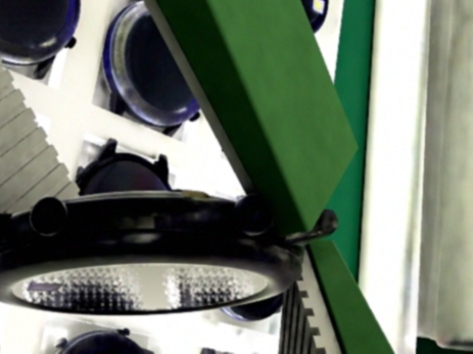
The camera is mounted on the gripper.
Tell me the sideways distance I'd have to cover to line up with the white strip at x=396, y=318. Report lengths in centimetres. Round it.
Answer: Right 15 centimetres
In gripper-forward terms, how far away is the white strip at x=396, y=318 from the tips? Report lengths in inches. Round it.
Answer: Approximately 10 inches
